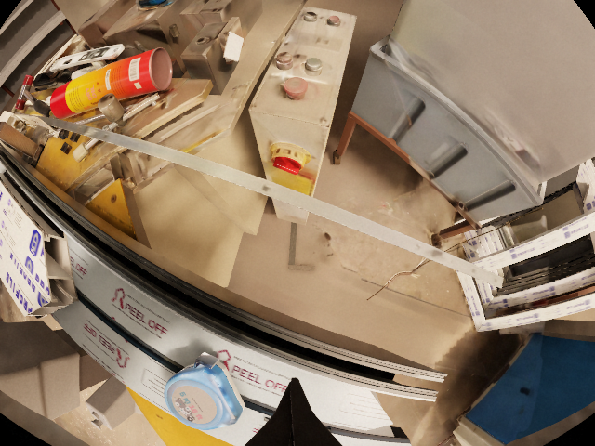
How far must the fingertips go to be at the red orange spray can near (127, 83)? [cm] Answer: 38
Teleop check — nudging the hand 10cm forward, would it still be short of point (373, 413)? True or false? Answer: False.
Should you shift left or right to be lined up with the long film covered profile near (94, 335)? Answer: left
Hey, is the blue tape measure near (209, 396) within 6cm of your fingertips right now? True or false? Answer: False.
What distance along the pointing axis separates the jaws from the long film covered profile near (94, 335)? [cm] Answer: 7
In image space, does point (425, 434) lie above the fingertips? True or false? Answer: False.
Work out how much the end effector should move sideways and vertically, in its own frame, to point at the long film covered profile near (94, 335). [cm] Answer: left 23 / down 6
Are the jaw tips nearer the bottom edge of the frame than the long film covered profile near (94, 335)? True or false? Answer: True.
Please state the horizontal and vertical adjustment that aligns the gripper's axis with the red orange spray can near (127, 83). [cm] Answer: left 23 / up 25
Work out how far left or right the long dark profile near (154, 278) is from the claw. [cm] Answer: left 14
